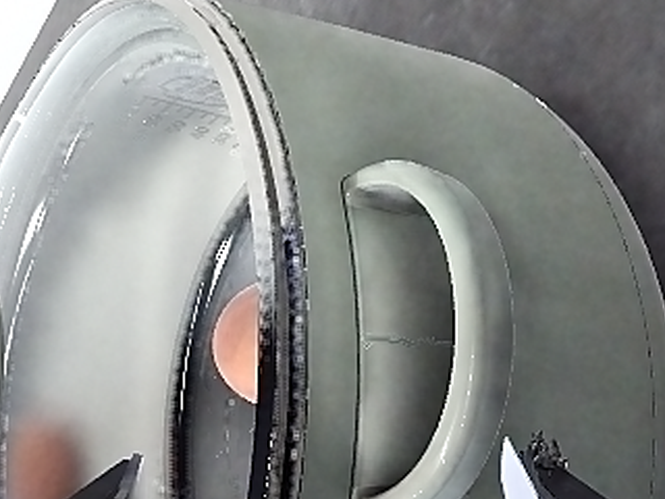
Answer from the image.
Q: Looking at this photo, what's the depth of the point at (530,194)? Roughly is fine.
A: 9 inches
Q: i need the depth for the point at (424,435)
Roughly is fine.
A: 8 inches
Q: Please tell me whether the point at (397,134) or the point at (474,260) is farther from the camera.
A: The point at (397,134)
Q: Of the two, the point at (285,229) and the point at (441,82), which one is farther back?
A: The point at (441,82)
